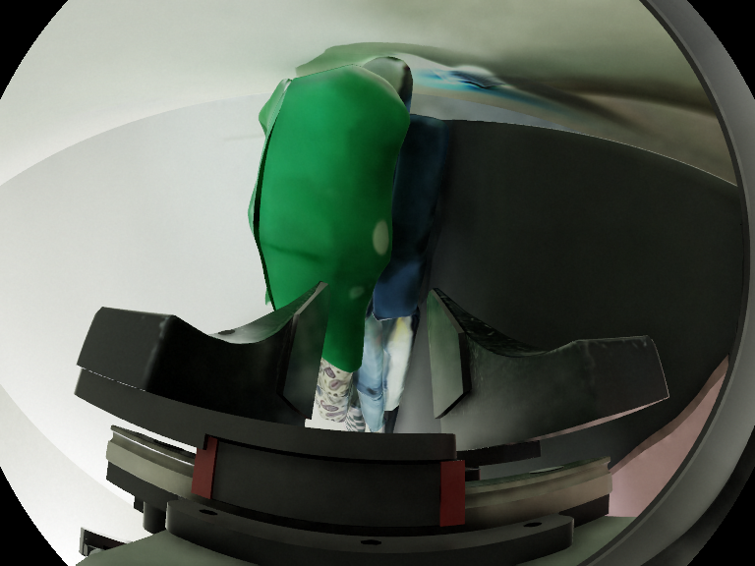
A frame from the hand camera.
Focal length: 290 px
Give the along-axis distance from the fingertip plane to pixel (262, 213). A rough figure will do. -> 4 centimeters
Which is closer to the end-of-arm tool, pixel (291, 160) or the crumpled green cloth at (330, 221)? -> The crumpled green cloth at (330, 221)
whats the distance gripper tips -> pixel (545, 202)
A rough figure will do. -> 9 centimeters
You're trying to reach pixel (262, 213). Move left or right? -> Left
